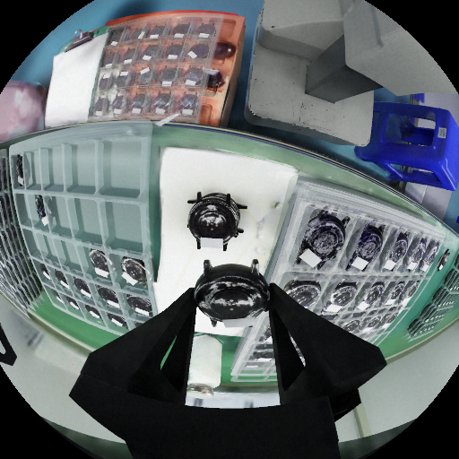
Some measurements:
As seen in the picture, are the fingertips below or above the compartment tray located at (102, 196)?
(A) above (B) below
B
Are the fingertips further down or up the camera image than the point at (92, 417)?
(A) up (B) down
A
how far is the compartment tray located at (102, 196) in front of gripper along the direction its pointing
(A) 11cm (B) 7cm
B
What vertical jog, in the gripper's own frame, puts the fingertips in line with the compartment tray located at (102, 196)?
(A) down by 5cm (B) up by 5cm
B
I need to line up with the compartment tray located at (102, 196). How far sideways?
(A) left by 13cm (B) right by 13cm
A
